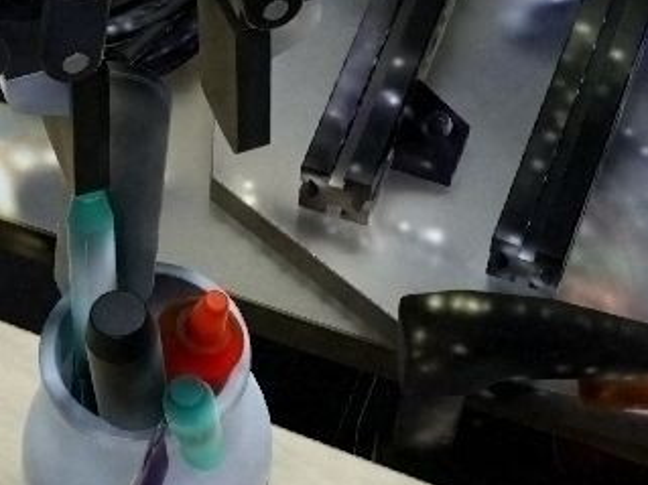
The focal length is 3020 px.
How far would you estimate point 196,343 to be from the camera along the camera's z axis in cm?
71.0

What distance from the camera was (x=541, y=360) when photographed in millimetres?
875

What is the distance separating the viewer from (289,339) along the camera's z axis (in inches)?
36.78

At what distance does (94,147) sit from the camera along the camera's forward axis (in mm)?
585

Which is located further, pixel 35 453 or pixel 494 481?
pixel 494 481

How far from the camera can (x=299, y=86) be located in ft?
3.135

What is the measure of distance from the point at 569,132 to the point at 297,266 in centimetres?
9.4

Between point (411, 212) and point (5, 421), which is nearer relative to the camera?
point (5, 421)

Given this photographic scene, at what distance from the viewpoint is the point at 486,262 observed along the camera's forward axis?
92.3cm

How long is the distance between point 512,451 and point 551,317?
0.081 meters

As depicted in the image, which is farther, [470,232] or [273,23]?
[470,232]

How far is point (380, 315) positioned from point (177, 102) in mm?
105

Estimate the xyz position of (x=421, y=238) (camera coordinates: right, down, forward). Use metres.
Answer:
(0.030, -0.001, 0.926)

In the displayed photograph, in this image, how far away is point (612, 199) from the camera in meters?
0.938

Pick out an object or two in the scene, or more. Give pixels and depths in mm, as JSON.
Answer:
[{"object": "black marker", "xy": [114, 356], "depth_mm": 678}, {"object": "teal pen", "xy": [204, 455], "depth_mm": 715}]

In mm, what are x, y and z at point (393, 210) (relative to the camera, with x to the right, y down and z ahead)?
(21, -10, 931)

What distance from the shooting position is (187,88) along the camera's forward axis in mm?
967

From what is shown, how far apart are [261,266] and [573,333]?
11.2cm
